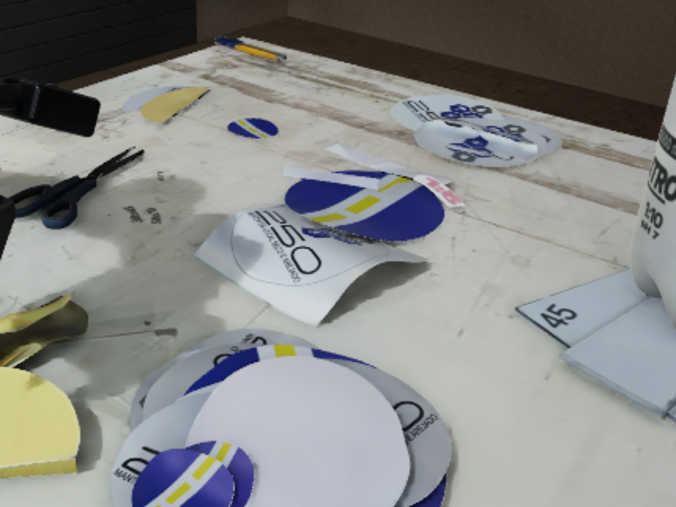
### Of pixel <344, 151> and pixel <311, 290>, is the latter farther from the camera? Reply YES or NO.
NO.

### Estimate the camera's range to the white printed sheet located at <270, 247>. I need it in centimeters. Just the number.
59.2

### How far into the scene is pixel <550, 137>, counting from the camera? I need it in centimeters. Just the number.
85.4

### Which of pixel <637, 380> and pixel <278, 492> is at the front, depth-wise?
pixel <278, 492>

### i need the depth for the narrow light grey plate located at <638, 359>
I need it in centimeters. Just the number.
53.1

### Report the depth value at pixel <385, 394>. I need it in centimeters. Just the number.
48.3

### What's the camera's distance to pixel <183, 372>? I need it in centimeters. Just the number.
48.6

